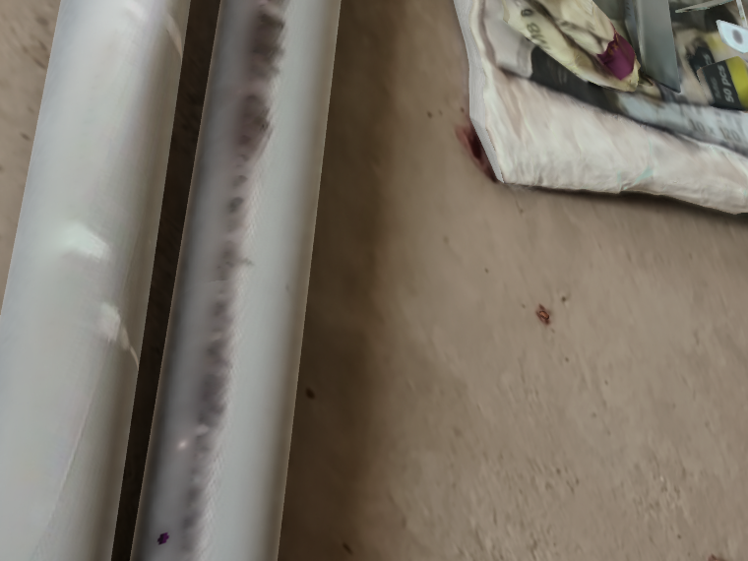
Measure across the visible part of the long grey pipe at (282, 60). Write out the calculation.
True span ≈ 7.7 cm
Endpoints: (212, 49), (333, 68)
Apparent span = sqrt((333 - 212)^2 + (68 - 49)^2) = 122 px
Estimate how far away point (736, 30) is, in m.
2.03
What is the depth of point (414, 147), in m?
1.86
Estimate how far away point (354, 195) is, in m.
1.79
